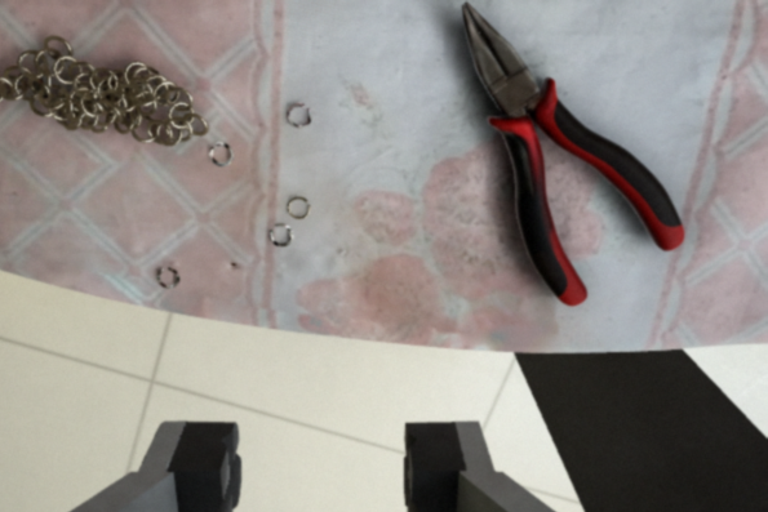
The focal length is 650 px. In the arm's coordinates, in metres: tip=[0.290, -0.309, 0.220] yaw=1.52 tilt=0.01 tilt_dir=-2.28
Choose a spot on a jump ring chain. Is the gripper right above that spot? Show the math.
Jump ring chain: at (143, 88)
Going straight down, the gripper lands at: (340, 244)
Error right in the image ≈ -0.067 m
Error up in the image ≈ 0.059 m
Image right, in the arm's axes = (cos(yaw), sin(yaw)) = (cos(1.52), sin(1.52)) = (0.051, 0.999)
Image up, in the arm's axes = (-sin(yaw), cos(yaw)) = (-0.999, 0.051)
Move = error right * image right + error up * image up = -0.067 * (0.051, 0.999) + 0.059 * (-0.999, 0.051) = (-0.062, -0.064) m
Goal = tip + move = (0.290, -0.309) + (-0.062, -0.064) = (0.228, -0.373) m
Distance to move = sqrt((-0.062)^2 + (-0.064)^2) = 0.089 m
Lined up (within 0.02 m)? 0.089 >= 0.02, so no
